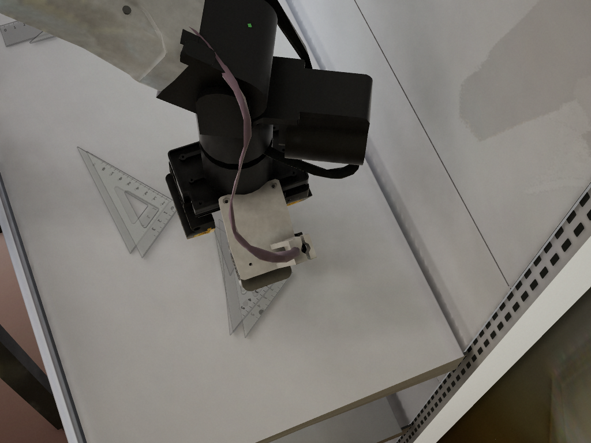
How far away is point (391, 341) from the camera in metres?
0.810

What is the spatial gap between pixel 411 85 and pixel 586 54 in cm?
26.0

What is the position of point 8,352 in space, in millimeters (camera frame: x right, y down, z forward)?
(-431, 196, 1338)

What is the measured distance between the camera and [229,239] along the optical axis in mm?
701

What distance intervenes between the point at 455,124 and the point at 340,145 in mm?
92

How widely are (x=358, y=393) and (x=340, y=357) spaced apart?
0.117 ft

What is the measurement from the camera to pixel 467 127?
2.101 ft

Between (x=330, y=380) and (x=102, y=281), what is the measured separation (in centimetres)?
23.0

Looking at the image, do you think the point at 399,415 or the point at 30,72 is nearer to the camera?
the point at 30,72

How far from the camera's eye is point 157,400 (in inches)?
30.81

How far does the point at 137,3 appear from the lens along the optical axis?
528mm

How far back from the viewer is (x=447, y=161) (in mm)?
701

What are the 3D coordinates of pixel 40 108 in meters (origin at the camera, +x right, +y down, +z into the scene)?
(-0.257, -0.114, 0.898)

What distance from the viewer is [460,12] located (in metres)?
0.586

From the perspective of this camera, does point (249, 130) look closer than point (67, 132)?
Yes

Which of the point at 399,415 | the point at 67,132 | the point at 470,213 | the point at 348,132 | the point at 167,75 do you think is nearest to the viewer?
the point at 167,75

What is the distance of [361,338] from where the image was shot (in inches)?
31.93
